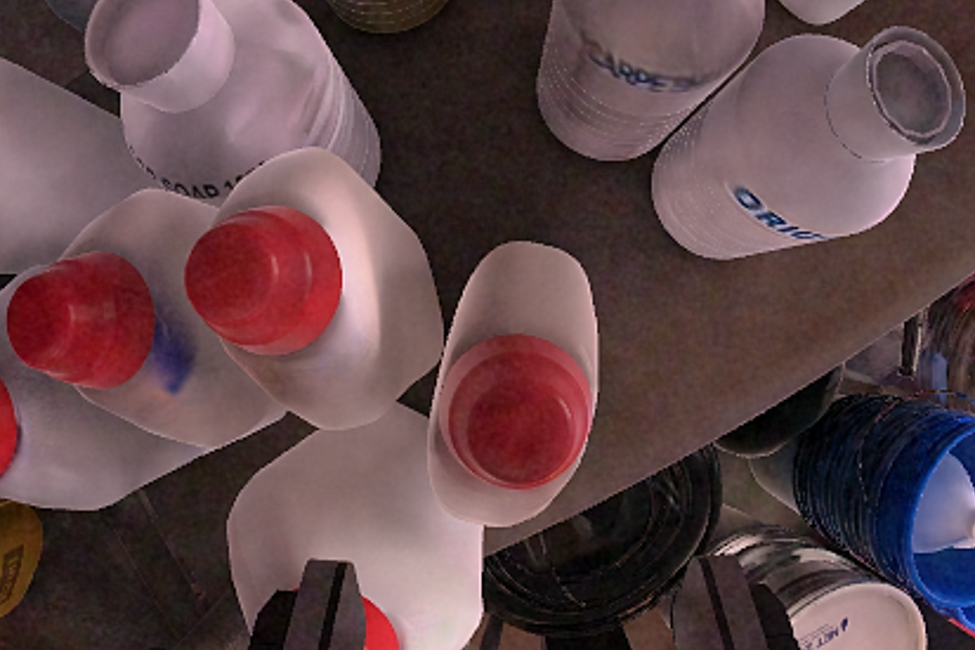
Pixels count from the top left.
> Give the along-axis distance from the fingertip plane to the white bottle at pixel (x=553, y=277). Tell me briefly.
8.9 cm along the approach axis.
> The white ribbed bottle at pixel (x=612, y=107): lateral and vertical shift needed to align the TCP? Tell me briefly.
4.8 cm right and 2.9 cm up should do it.
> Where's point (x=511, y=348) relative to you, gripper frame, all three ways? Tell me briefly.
Move the gripper 0.1 cm left, 1.8 cm up and 5.2 cm forward.
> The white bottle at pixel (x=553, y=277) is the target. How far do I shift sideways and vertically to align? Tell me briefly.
1.1 cm right and 1.5 cm up.
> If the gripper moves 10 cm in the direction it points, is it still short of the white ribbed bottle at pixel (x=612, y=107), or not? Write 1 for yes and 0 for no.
1
